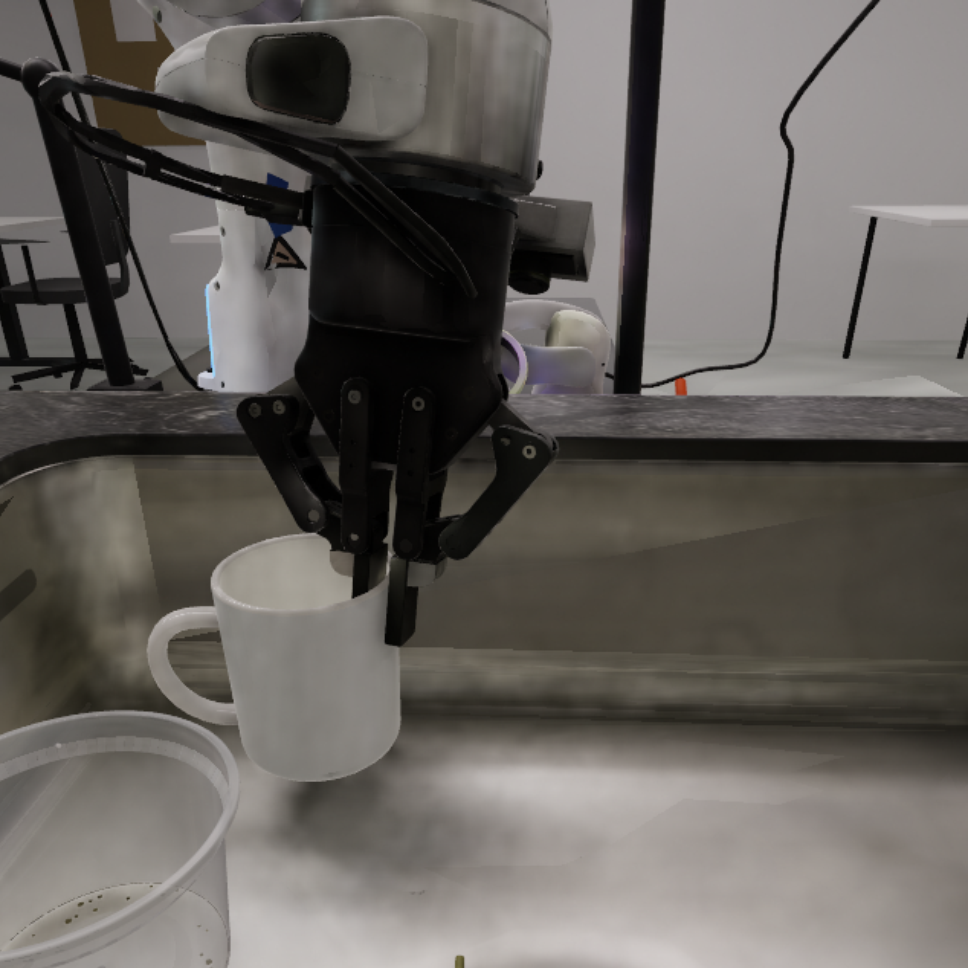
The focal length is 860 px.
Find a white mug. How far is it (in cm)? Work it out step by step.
Position in the image: (287, 686)
Endpoints: (151, 669), (398, 650)
Size in the image = √((398 − 151)² + (669 − 650)²) = 248 px
Actual size ≈ 10.3 cm
Depth = focal length × actual size / size in the image = 860 × 10.3 / 248 = 35.7 cm
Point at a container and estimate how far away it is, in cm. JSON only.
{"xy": [125, 890], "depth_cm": 34.9}
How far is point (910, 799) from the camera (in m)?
0.399
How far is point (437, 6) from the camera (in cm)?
26.3
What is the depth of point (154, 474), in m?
0.440
